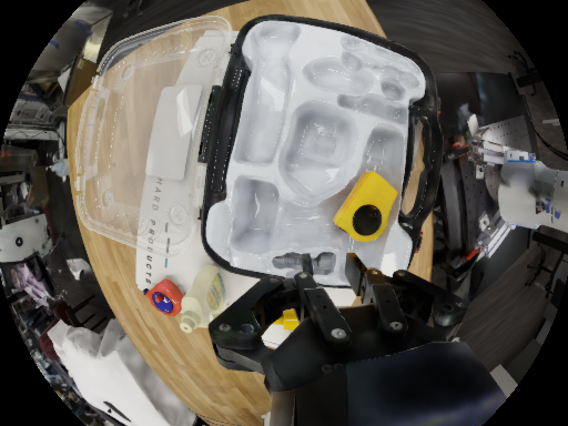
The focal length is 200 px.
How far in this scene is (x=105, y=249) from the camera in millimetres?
377

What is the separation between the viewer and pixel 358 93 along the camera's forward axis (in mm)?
162

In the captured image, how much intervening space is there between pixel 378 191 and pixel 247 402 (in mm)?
763

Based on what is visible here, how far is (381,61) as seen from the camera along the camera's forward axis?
14.5cm

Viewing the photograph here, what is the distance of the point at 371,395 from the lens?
0.026 meters

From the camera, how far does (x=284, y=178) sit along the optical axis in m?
0.171

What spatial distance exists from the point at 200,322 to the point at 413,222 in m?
0.249

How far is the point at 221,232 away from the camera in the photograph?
18.6cm

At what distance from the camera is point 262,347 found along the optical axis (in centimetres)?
7.2

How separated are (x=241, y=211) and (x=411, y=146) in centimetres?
18.4

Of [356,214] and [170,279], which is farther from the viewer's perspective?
[170,279]

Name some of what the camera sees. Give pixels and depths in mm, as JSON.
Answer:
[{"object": "yellow tape measure", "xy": [367, 223], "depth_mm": 177}, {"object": "bottle", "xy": [199, 307], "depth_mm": 172}]

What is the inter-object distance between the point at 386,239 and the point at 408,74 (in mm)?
178

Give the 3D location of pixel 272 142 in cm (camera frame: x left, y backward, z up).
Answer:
(1.1, -18.2, 6.7)

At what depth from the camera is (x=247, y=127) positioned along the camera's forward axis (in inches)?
6.83

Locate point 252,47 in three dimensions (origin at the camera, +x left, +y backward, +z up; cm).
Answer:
(3.1, -14.9, 16.5)

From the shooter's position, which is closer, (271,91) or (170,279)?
(271,91)

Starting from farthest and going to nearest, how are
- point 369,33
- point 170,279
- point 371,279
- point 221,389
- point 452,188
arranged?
1. point 221,389
2. point 452,188
3. point 170,279
4. point 369,33
5. point 371,279
